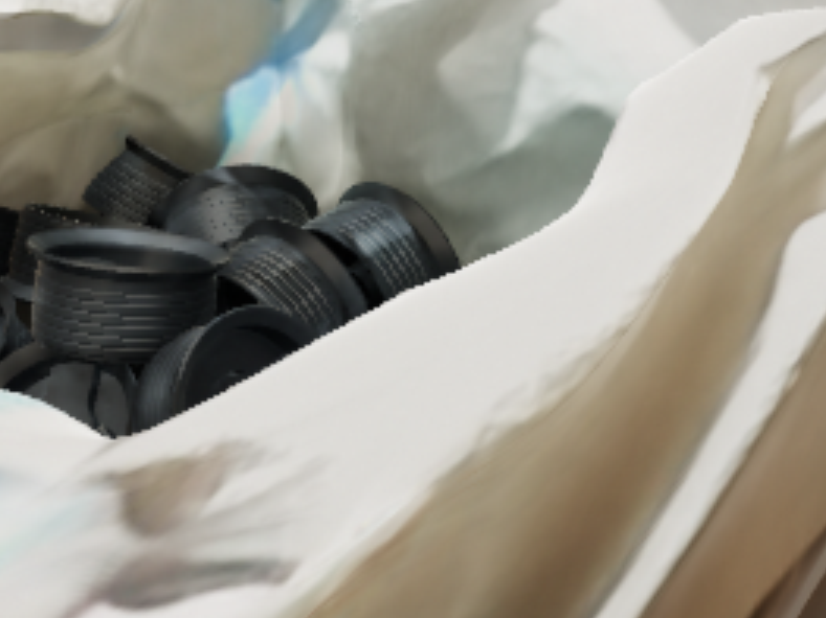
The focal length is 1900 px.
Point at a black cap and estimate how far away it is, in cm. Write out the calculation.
Position in the image: (136, 277)
Opposite edges: (35, 291), (216, 301)
Apparent size = √((216 - 35)² + (301 - 291)²) = 181 px
Real size ≈ 6.6 cm
Depth = focal length · real size / apparent size = 1900 · 6.6 / 181 = 69.3 cm
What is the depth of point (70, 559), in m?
0.496
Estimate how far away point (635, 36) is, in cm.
69.9
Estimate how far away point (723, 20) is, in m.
0.668
